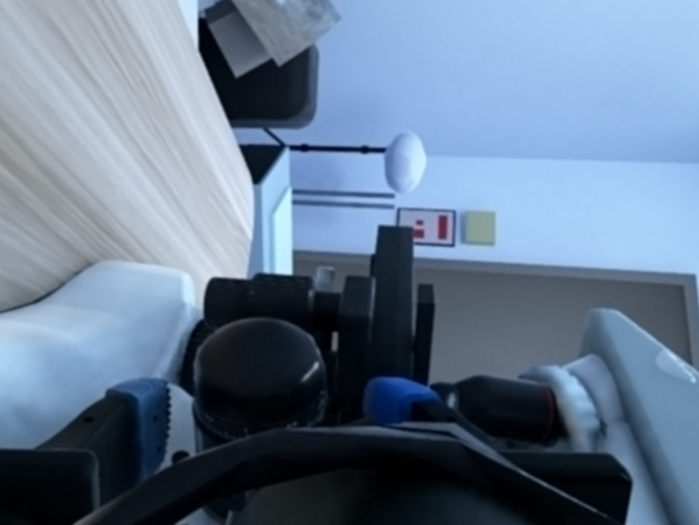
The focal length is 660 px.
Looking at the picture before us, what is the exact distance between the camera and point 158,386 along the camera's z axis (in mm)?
191

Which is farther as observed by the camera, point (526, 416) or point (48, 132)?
point (48, 132)

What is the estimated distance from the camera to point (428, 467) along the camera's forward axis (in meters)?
0.093

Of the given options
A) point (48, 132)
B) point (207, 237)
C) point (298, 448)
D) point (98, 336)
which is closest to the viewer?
point (298, 448)

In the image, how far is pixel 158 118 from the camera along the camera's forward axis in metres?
0.451

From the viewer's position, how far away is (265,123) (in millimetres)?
1987

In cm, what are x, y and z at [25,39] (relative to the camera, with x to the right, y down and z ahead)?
(-14.7, -10.1, 27.9)

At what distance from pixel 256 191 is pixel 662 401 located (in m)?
1.717

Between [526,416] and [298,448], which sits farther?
[526,416]

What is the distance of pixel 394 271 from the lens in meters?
0.291

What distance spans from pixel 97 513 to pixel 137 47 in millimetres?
392

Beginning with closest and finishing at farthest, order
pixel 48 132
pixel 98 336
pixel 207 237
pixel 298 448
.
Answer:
pixel 298 448
pixel 98 336
pixel 48 132
pixel 207 237

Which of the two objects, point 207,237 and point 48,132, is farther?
point 207,237

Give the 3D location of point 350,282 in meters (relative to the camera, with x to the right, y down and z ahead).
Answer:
(-0.001, 0.007, 0.255)

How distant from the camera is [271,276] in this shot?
0.250 m

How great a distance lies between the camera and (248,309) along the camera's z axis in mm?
242

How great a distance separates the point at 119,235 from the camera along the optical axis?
0.398 metres

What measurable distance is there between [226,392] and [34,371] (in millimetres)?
75

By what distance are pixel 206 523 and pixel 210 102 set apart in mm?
439

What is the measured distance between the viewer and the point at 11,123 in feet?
0.895

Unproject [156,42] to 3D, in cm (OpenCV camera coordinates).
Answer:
(-13.3, -15.1, 43.6)

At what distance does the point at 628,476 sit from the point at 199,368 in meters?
0.115

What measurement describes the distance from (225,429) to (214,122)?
1.460 ft
